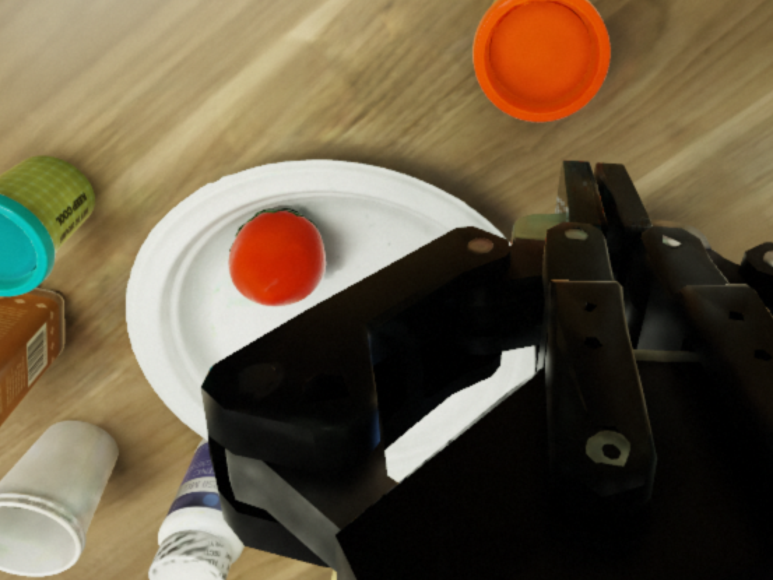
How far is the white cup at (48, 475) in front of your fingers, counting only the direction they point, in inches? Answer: 4.1 inches
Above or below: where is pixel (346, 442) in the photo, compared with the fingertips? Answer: Below
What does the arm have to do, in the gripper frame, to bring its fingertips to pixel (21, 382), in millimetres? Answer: 259 millimetres to the left, 154 millimetres down, 103 millimetres forward
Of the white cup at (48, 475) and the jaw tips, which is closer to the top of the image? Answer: The jaw tips
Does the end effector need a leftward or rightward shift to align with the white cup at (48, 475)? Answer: Left
